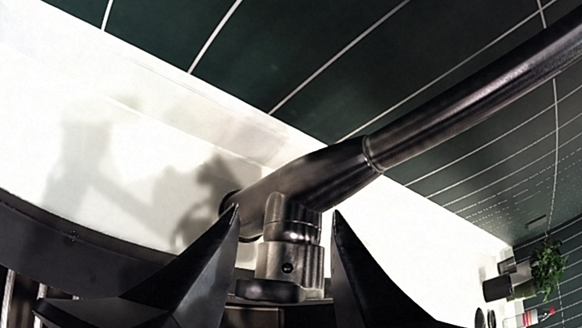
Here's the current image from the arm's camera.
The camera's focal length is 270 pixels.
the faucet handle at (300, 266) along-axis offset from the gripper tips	0.008 m
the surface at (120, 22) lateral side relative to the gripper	left
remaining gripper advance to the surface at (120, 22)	0.083 m
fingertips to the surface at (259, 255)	0.018 m to the left, 0.049 m down, 0.017 m forward
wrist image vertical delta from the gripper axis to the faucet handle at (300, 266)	0.045 m down
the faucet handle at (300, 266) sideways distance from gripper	0.006 m to the right
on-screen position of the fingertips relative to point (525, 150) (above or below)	below
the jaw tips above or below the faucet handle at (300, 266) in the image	above
